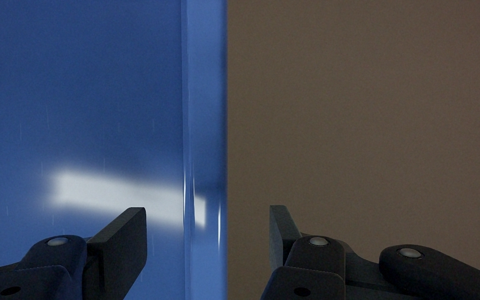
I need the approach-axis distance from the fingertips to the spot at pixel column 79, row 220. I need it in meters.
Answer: 0.045
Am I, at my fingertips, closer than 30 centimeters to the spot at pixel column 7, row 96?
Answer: Yes
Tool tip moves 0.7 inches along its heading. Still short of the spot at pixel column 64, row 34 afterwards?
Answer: Yes
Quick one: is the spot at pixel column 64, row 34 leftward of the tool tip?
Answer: Yes
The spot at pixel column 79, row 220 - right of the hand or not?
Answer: No
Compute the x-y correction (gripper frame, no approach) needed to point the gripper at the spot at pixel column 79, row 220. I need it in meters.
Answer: 0.072 left, 0.011 down
